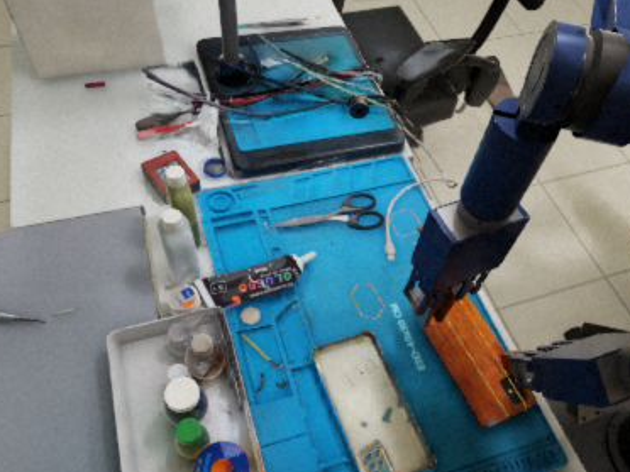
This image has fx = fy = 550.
Q1. I want to know how far the scissors at pixel 346,208 is from the phone case at pixel 385,420. In mm, please.
A1. Around 292 millimetres

Q2. What is the depth value of the black glue tube at pixel 227,293 in mm?
A2. Around 658 millimetres

Q3. Camera-to-point 436,139 range in mm?
A3. Around 2054 millimetres

Q4. Which lies at the greater depth: the blue silicone work mat at pixel 297,462 or the scissors at pixel 346,208?
A4. The scissors

Q5. What's the camera depth reading for the phone case at pixel 385,420 in mm?
A5. Around 585 millimetres

Q6. For this image, determine the depth of point 100,115. In mm, please.
A6. Around 845 millimetres

Q7. Report the depth value at point 243,461. In mm, please.
A7. Around 528 millimetres

